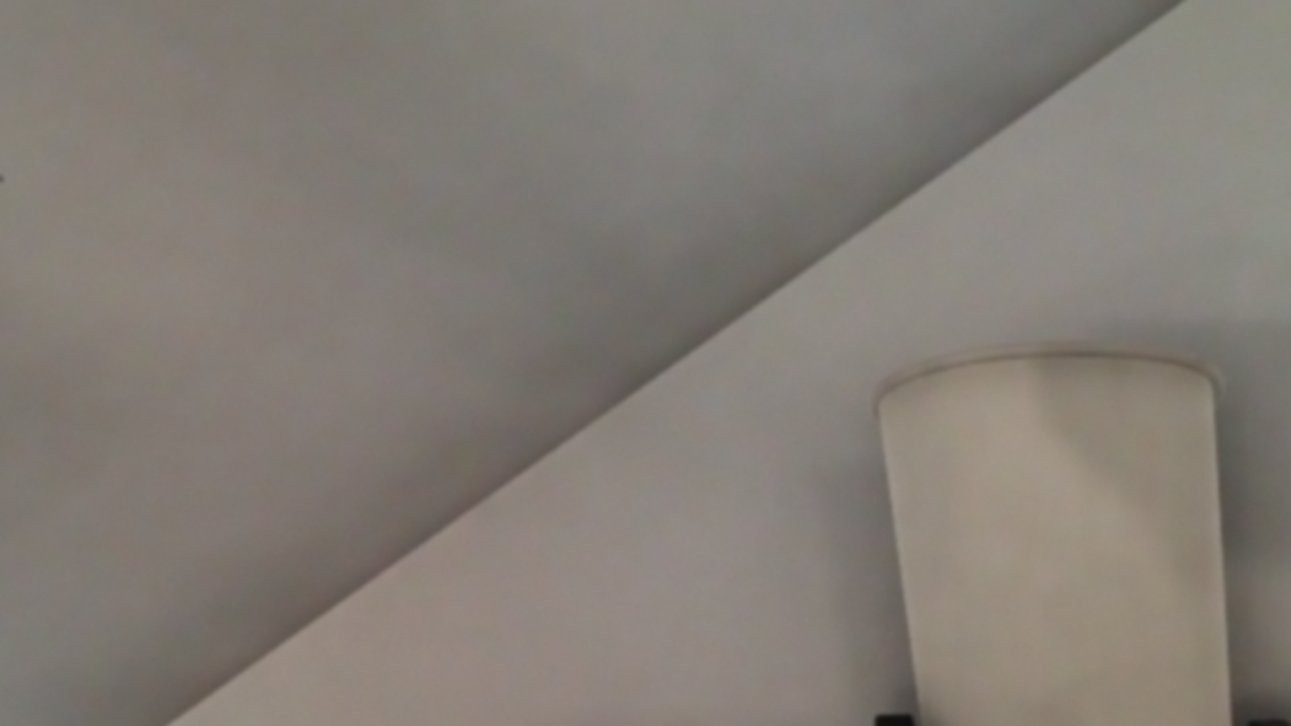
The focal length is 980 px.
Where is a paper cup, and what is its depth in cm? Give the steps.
Position in the image: (1112, 440)
Edge pixels: (899, 559), (1222, 552)
Apparent span = √((1222 − 899)² + (559 − 552)²) = 323 px
Real span ≈ 5.7 cm
Depth = focal length × real span / apparent span = 980 × 5.7 / 323 = 17.3 cm
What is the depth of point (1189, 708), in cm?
15.8
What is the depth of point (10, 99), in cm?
18.5
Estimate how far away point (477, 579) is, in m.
0.289
